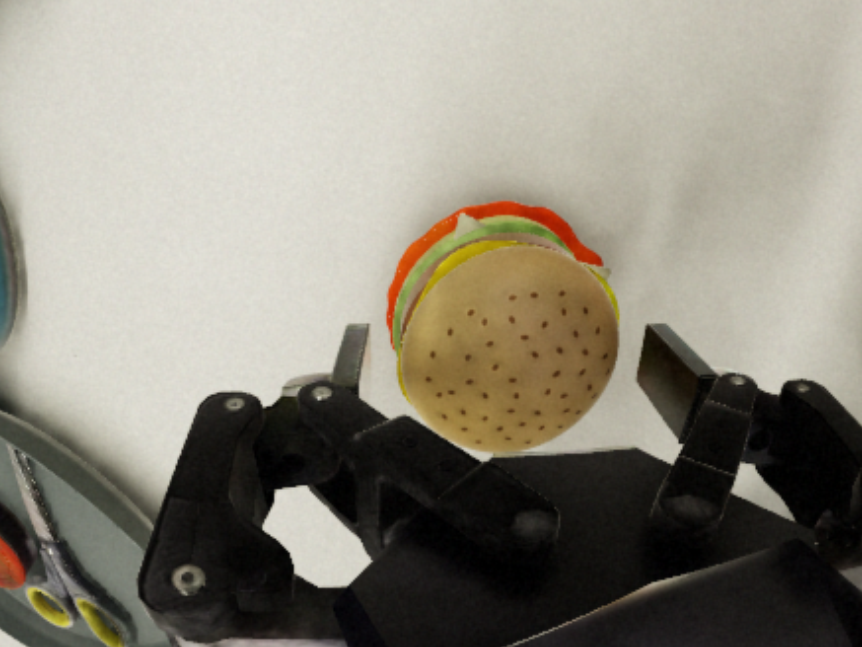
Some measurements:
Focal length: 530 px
what's the forward distance to the scissors at 52,551 from the fingertips along the gripper's pointing direction
Report lengths in cm. A rough figure will do. Reply in plain English.
=> Approximately 2 centimetres.
How far does pixel 324,133 lie from the point of view of this shot in cm? A rough figure will do. Reply in plain English.
=> The camera is 18 centimetres from pixel 324,133.
how far is the scissors at 52,551 off the gripper centerline, left or right in cm? A rough figure will do. Reply in plain English.
=> 25 centimetres to the left.
how much do i slide the jaws over and up or down so they're lined up on pixel 324,133
Report lengths in cm. A rough figure will do. Reply in plain English.
=> Just 6 centimetres to the left and 6 centimetres up.
